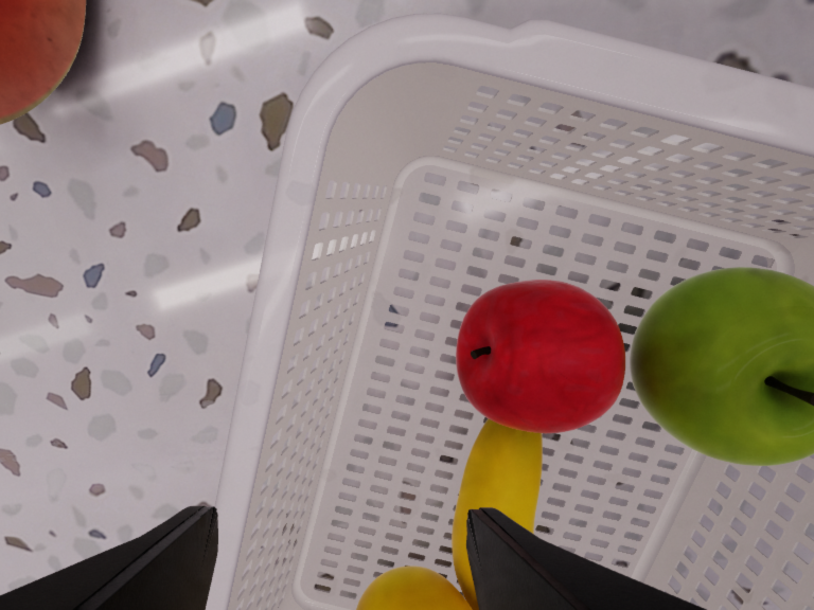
Set the gripper width for the red apple at (511, 373): how wide is it?
6.8 centimeters
Let me know the depth of the green apple at (727, 334).
19.5 centimeters
What's the camera's distance to the white plastic basket at (377, 144)?
19.5 centimeters
